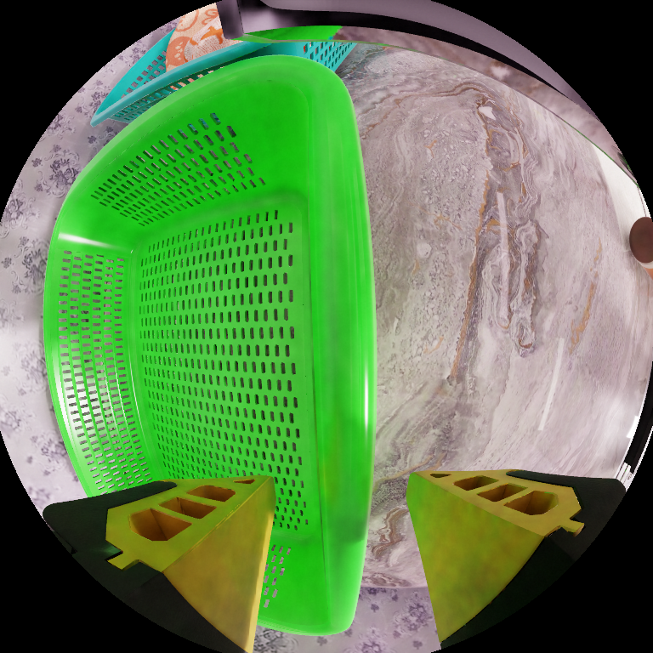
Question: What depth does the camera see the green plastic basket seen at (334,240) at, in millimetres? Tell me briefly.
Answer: Roughly 50 millimeters from the viewpoint.

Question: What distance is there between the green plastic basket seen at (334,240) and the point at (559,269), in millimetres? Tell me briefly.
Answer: About 196 millimeters, straight-line.

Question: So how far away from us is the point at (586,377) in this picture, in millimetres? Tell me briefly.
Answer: 113 millimeters from the camera.

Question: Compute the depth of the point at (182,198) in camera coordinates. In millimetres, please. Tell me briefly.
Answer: 140 millimeters or so.

